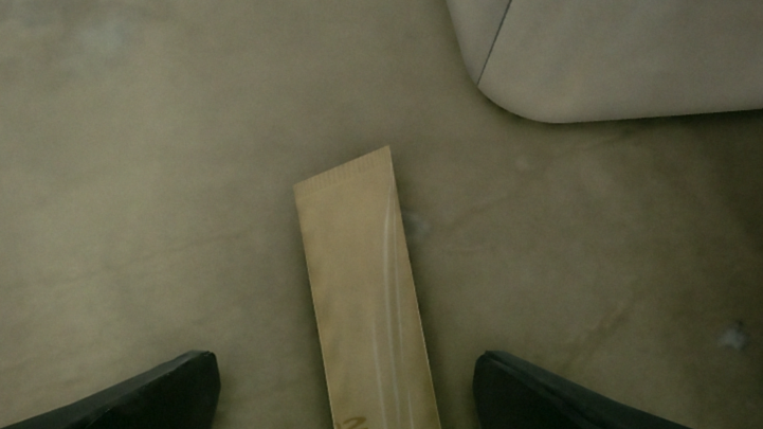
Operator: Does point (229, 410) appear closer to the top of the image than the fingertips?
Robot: no
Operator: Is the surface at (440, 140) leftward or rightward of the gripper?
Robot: right
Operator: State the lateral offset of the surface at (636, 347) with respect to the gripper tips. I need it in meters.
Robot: 0.067 metres right
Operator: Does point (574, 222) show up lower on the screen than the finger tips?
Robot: no
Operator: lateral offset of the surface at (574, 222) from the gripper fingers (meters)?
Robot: 0.058 metres right
